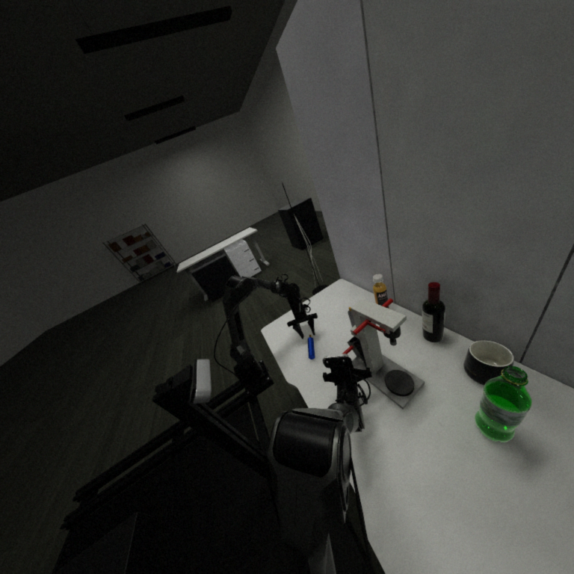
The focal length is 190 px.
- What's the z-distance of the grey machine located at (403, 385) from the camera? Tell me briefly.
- Somewhere near 58.0 centimeters.
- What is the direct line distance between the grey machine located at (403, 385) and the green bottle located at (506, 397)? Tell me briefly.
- ~25.0 centimeters
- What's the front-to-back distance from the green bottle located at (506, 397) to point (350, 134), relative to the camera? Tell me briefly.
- Around 26.1 centimeters deeper.
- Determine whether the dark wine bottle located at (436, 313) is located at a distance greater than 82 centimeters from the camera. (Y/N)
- N.
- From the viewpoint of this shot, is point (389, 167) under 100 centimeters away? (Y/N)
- Y.
